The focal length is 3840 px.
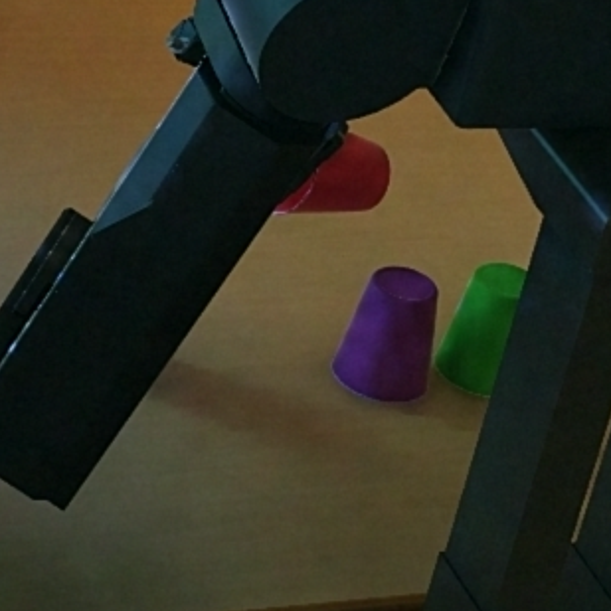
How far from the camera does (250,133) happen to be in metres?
2.235

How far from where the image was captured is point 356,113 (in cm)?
224.3

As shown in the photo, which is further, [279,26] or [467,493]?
[467,493]

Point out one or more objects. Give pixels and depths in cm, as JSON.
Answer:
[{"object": "purple plastic cup", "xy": [404, 315], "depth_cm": 286.7}]

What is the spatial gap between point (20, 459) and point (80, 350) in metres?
0.096

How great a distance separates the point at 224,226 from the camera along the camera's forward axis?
7.460 feet

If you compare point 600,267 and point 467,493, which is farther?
point 467,493

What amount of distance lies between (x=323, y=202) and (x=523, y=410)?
0.523 m

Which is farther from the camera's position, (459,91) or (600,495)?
(600,495)

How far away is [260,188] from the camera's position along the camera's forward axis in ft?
7.412

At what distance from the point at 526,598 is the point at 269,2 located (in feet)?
1.404

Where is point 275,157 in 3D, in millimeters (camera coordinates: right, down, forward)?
(-17, -87, 2242)

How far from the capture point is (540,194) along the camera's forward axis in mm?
2261

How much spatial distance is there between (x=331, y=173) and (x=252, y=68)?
58.5 cm

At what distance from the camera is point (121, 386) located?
2.356 metres

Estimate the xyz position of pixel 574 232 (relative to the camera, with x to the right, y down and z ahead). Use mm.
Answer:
(156, -42, 2226)

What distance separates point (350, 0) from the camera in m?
2.168

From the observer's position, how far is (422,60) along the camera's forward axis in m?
2.226
